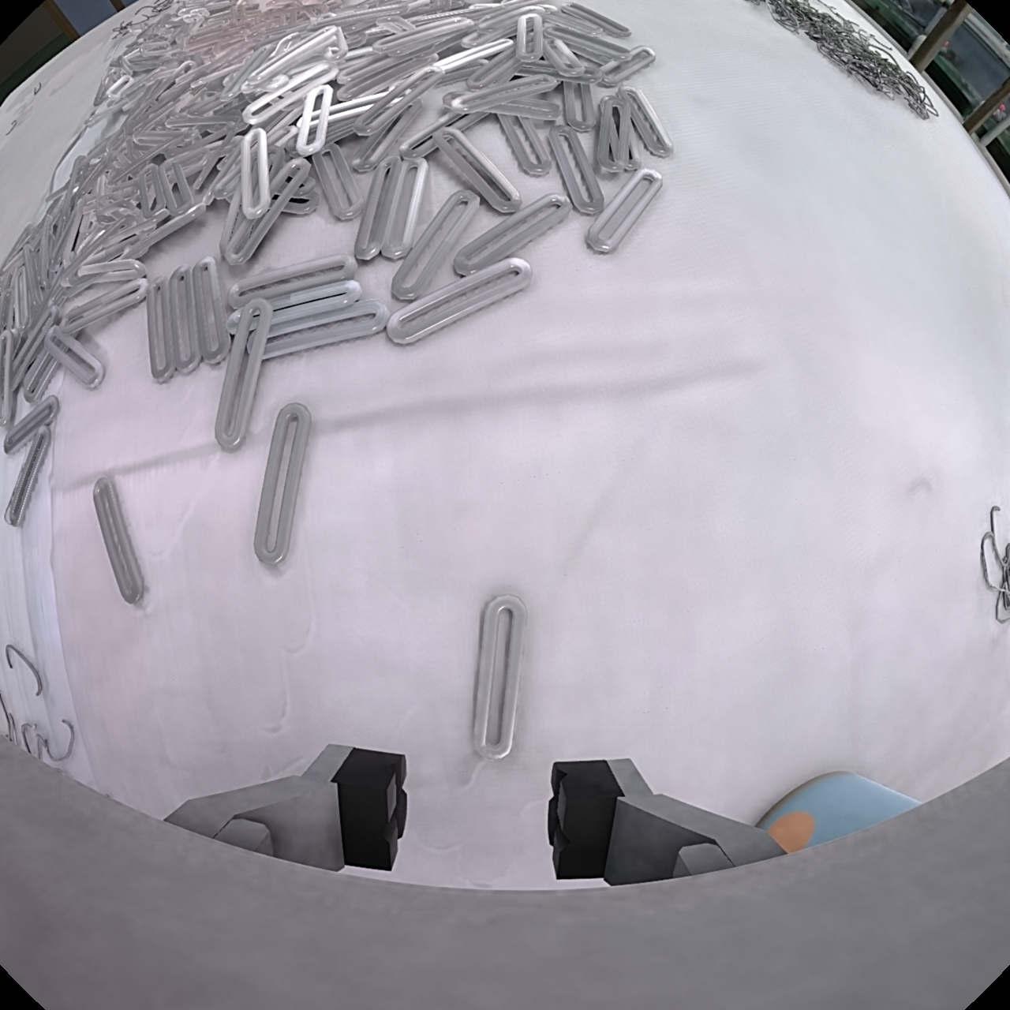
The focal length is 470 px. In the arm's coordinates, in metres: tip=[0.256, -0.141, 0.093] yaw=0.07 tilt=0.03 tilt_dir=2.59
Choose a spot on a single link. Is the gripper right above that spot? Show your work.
Single link: pixel (413, 255)
Going straight down, the gripper lands at: (489, 689)
Gap right in the image ≈ -0.037 m
Gap up in the image ≈ 0.157 m
Image right, in the arm's axes = (cos(yaw), sin(yaw)) = (cos(0.07), sin(0.07)) = (0.998, 0.070)
Image up, in the arm's axes = (-sin(yaw), cos(yaw)) = (-0.070, 0.998)
Move = gap right × image right + gap up × image up = -0.037 × (0.998, 0.070) + 0.157 × (-0.070, 0.998) = (-0.048, 0.154) m
Goal = tip + move = (0.256, -0.141) + (-0.048, 0.154) = (0.208, 0.013) m
Distance to move = √((-0.048)² + 0.154²) = 0.161 m
Lined up (within 0.02 m)? 0.161 ≥ 0.02, so no
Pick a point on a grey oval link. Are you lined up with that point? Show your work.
Grey oval link: pixel (509, 730)
Going straight down, the gripper lands at: (489, 689)
Gap right in the image ≈ 0.008 m
Gap up in the image ≈ -0.016 m
Image right, in the arm's axes = (cos(yaw), sin(yaw)) = (cos(0.07), sin(0.07)) = (0.998, 0.070)
Image up, in the arm's axes = (-sin(yaw), cos(yaw)) = (-0.070, 0.998)
Move = gap right × image right + gap up × image up = 0.008 × (0.998, 0.070) + (-0.016) × (-0.070, 0.998) = (0.009, -0.015) m
Goal = tip + move = (0.256, -0.141) + (0.009, -0.015) = (0.265, -0.156) m
Distance to move = √(0.009² + (-0.015)²) = 0.017 m
Lined up (within 0.02 m)? 0.017 < 0.02, so yes
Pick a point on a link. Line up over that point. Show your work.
Link: pixel (95, 364)
Going straight down, the gripper lands at: (489, 689)
Gap right in the image ≈ -0.198 m
Gap up in the image ≈ 0.121 m
Image right, in the arm's axes = (cos(yaw), sin(yaw)) = (cos(0.07), sin(0.07)) = (0.998, 0.070)
Image up, in the arm's axes = (-sin(yaw), cos(yaw)) = (-0.070, 0.998)
Move = gap right × image right + gap up × image up = -0.198 × (0.998, 0.070) + 0.121 × (-0.070, 0.998) = (-0.206, 0.107) m
Goal = tip + move = (0.256, -0.141) + (-0.206, 0.107) = (0.050, -0.034) m
Distance to move = √((-0.206)² + 0.107²) = 0.232 m
Lined up before the move (within 0.02 m)? 0.232 ≥ 0.02, so no
